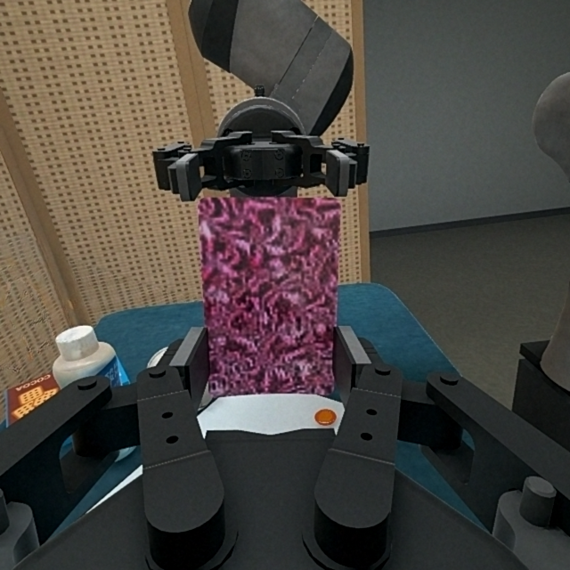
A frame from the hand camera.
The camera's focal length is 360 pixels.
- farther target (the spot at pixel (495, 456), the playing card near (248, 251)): playing card near (248, 251)
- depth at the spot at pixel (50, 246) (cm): 105
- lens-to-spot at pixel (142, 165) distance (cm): 103
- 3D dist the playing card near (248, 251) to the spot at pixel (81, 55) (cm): 107
